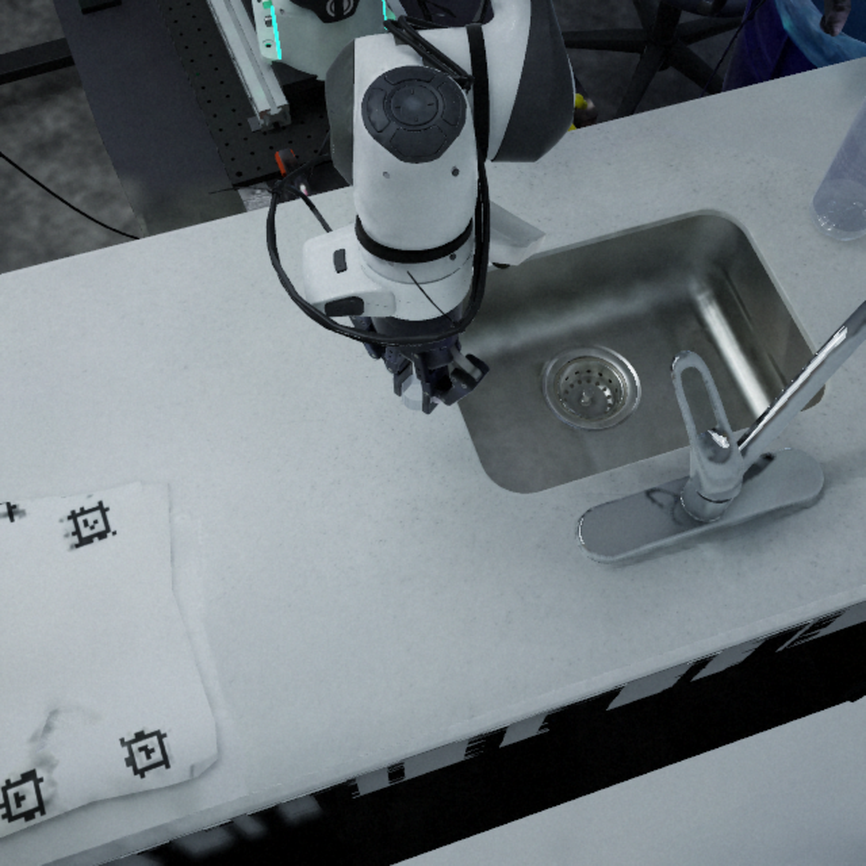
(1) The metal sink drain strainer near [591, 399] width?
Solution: around 3.1 in
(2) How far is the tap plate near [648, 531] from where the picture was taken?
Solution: around 39.6 in
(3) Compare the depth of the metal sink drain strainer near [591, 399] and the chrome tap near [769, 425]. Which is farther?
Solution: the metal sink drain strainer
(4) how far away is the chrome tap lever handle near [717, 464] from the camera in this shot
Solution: around 37.1 in
